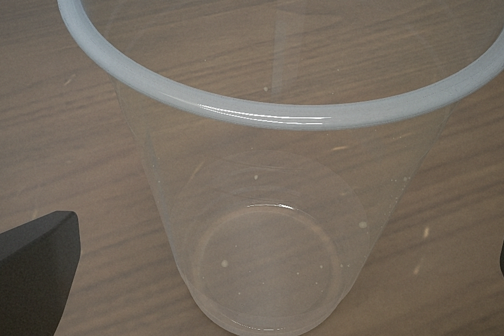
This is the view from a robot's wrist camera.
1. To grab the spot at (x=161, y=304), do I steer left or right?
Left.
2. To grab the spot at (x=405, y=220), do I steer left or right?
Right.
3. By how much should the gripper move forward to bring its tips level with the spot at (x=161, y=304)?
0.065 m.
4. How far forward of the tool tip is the spot at (x=405, y=220), along the tool axis?
0.099 m.
5. Using the camera on my hand, how far up or down is the spot at (x=161, y=304) from where I point?
0.061 m down.
